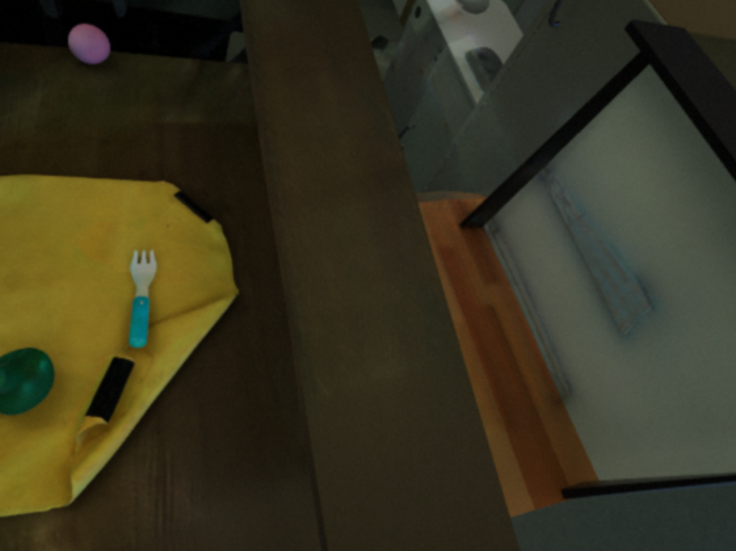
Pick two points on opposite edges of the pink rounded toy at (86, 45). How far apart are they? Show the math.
Actual span ≈ 4.1 cm
Edges: (76, 56), (101, 31)
Span in the image = √((101 − 76)² + (56 − 31)²) = 35 px
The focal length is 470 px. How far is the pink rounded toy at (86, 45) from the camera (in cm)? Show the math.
Depth = focal length × actual span ÷ span in the image = 470 × 4.1 ÷ 35 = 55.1 cm
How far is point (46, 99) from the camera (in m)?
0.51
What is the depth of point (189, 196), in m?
0.50
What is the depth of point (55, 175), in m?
0.47
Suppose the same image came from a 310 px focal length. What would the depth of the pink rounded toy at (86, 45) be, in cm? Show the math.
Depth = focal length × actual span ÷ span in the image = 310 × 4.1 ÷ 35 = 36.3 cm
